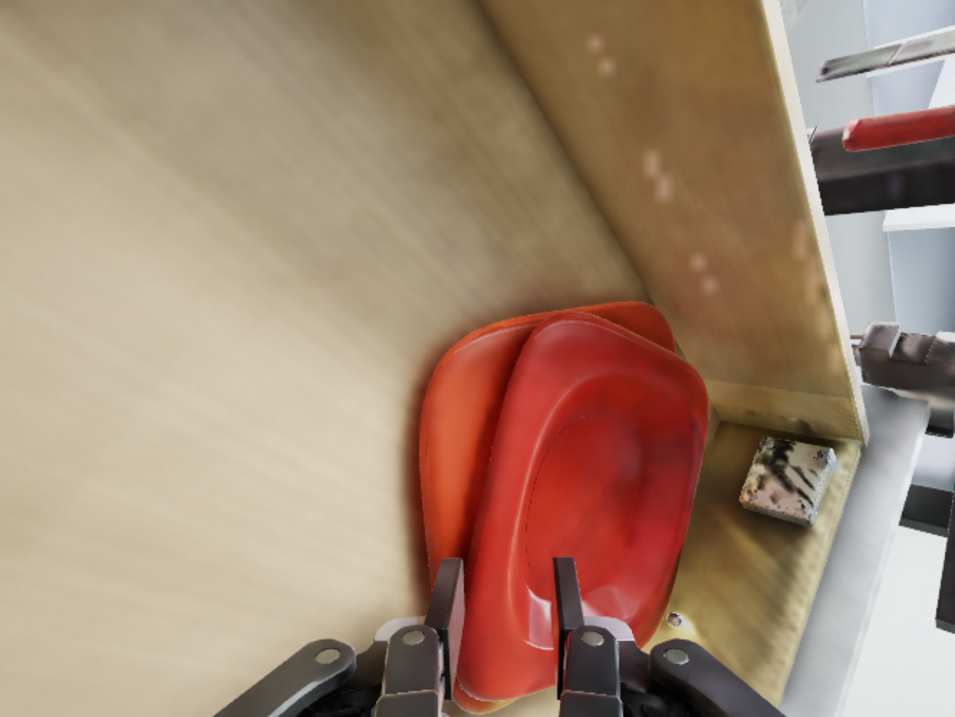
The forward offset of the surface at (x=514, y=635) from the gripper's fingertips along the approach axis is 14 millimetres.
